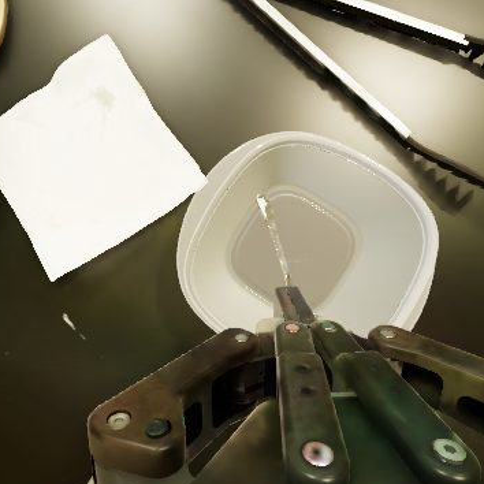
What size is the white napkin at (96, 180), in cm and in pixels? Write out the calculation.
Physical span: about 15.9 cm
Opposite edges: (37, 91), (132, 235)
Apparent span = sqrt((132 - 37)^2 + (235 - 91)^2) = 173 px
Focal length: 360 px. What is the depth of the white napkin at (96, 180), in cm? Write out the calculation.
Depth = focal length * physical span / apparent span = 360 * 15.9 / 173 = 33.1 cm
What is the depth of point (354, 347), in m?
0.112
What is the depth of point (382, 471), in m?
0.073
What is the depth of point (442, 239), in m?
0.329
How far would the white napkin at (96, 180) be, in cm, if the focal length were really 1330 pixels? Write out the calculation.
Depth = focal length * physical span / apparent span = 1330 * 15.9 / 173 = 122.2 cm
